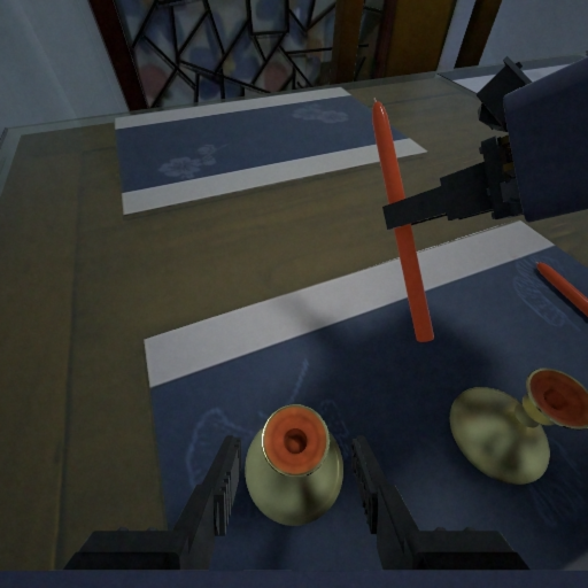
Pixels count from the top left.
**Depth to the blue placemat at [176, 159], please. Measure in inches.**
Somewhere near 18.5 in.

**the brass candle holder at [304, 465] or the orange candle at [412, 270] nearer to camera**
It looks like the brass candle holder is nearer.

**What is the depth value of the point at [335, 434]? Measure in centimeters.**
Maybe 22.7 cm.

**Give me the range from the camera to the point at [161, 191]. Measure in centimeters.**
The point at [161, 191] sits about 41.8 cm away.

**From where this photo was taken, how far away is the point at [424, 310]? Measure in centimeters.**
Close to 21.1 cm.

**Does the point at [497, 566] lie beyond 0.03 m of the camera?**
yep

